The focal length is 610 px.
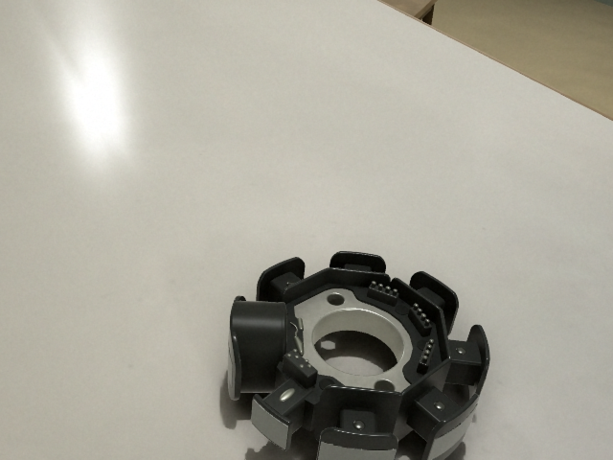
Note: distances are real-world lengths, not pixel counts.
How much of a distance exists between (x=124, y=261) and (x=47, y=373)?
6.4 cm

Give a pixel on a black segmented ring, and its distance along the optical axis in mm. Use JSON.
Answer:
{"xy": [350, 408], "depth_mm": 177}

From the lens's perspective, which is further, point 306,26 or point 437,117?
point 306,26

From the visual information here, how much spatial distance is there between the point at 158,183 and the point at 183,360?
0.417ft

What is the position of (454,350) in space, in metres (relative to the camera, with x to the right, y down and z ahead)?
(0.049, 0.040, 0.201)

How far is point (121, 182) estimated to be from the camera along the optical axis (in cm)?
31.7

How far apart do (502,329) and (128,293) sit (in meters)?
0.147

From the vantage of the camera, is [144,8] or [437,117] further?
[144,8]

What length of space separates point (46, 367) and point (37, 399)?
1.4 centimetres

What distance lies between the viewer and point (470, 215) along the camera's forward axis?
0.305 meters

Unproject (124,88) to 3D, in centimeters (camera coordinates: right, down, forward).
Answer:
(-12.4, -9.6, 42.1)

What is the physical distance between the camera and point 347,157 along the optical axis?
0.351 metres

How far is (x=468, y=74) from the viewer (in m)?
0.478

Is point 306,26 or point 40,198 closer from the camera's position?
point 40,198

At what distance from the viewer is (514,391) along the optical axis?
0.211 m

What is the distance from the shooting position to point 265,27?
557mm

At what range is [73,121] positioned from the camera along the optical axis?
1.231 feet

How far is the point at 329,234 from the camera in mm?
286
